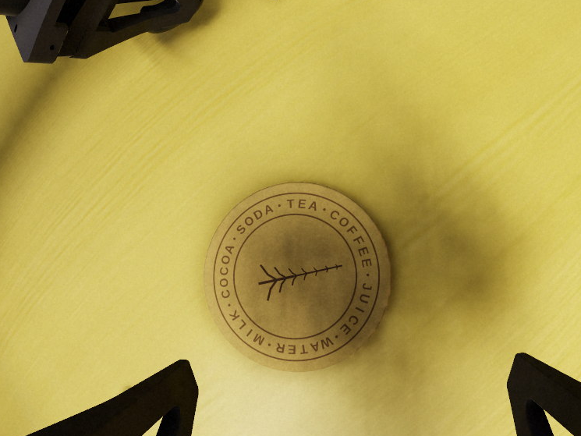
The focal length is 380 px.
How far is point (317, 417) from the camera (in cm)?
18.8
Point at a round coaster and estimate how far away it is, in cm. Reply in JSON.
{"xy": [331, 279], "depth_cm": 18.8}
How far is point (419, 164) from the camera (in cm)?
19.7
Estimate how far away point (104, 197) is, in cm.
20.3
